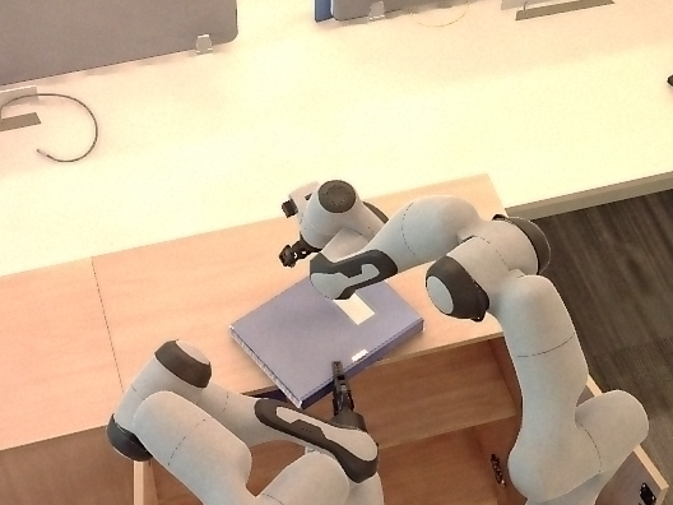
Q1. Estimate the camera's range to the spot at 29,273. (in cm)
A1. 302 cm.

Q2. How much distance lies between the blue folder at pixel 289,343 and the spot at 159,171, point to point? (in cm)
A2. 72 cm.

Q3. I'd like to know the distance between the spot at 365,156 and the spot at 477,315. (in cm)
A3. 122 cm.

Q4. Compute the norm of the vector from the spot at 29,273 to the spot at 245,401. (in cm)
A4. 72 cm.

Q5. Give the depth of the blue folder at pixel 289,343 relative to the camera. (in cm)
A5. 288 cm.

Q6. Compared with the spot at 365,156, is the spot at 477,315 farther from the camera? Reply YES or NO.
A6. NO.

Q7. Does the spot at 159,171 appear closer to the camera than the spot at 325,332 in this picture? Reply YES or NO.
A7. NO.

Q8. Looking at this photo, what's the depth of the spot at 543,473? (in cm)
A8. 226 cm.

